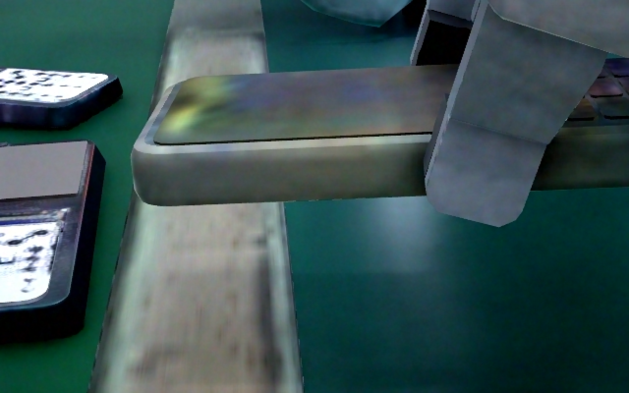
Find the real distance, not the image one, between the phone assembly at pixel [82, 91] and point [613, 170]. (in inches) 11.1 inches
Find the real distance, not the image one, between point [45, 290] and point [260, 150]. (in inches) 3.9 inches
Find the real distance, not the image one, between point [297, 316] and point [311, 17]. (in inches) 12.6 inches
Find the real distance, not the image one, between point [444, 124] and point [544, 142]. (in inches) 0.7 inches
